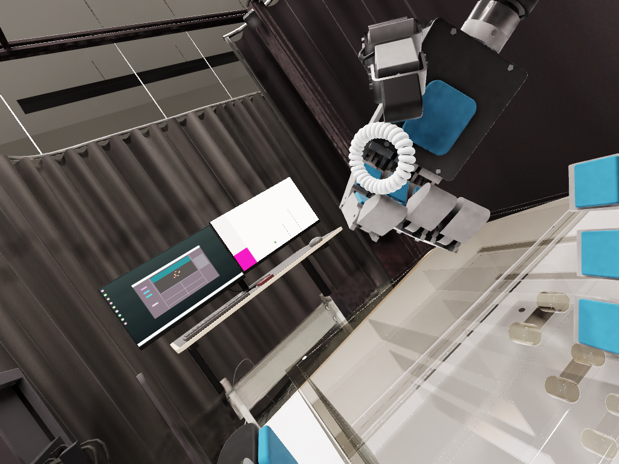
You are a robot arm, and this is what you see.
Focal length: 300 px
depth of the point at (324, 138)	1.9 metres.
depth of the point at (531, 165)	1.3 metres.
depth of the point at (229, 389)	1.5 metres.
